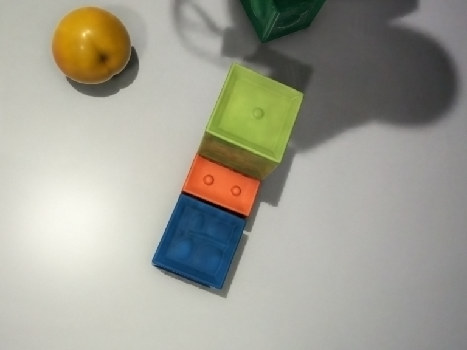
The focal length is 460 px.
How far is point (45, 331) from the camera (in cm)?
34.9
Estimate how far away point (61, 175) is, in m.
0.376
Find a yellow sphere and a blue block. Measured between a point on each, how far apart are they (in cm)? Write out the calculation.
Yellow sphere: pixel (94, 46), depth ~ 34.9 cm
Blue block: pixel (211, 233), depth ~ 33.7 cm
Offset across the image ~ 16.6 cm
Depth offset = 34.9 - 33.7 = 1.2 cm
Straight-line distance = sqrt(offset across the image**2 + depth offset**2) = sqrt(16.6**2 + 1.2**2) = 16.6 cm
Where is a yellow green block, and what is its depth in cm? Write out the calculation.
Location: (241, 121)
Edge pixels: (214, 107), (289, 138)
Size in the image = sqrt((289 - 214)**2 + (138 - 107)**2) = 81 px
True size ~ 5.3 cm
Distance = focal length * true size / size in the image = 460 * 5.3 / 81 = 30.1 cm
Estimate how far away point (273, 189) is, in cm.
40.7
